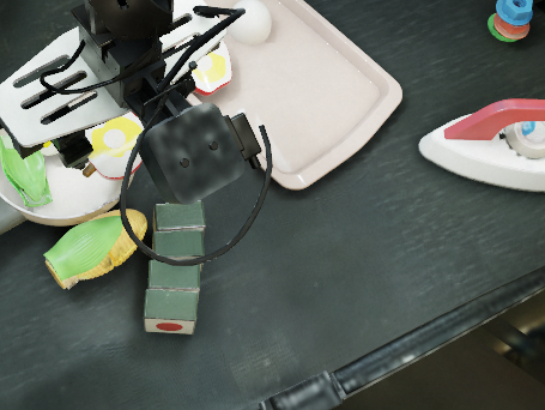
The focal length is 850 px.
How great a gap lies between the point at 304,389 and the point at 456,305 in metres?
0.16

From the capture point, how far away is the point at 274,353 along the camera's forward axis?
2.081 ft

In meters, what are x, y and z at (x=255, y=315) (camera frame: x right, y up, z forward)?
(-0.013, -0.084, 0.644)

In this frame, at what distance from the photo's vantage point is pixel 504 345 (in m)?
0.87

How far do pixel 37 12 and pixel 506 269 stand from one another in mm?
450

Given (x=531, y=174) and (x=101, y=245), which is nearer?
(x=101, y=245)

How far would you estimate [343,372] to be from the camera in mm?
636

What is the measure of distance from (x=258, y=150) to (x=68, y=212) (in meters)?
0.22

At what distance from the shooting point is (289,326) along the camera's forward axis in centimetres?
64.5

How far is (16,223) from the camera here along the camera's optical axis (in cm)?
62.5

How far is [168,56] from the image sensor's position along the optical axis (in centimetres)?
54.7

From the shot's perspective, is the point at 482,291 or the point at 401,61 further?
the point at 401,61

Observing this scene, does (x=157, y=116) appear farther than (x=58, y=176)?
No

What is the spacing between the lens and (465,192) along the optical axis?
717 mm

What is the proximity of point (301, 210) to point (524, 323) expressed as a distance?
299mm

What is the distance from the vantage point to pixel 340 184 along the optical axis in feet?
2.31

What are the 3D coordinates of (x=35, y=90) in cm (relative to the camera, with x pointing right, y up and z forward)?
(-14.1, 6.8, 50.6)
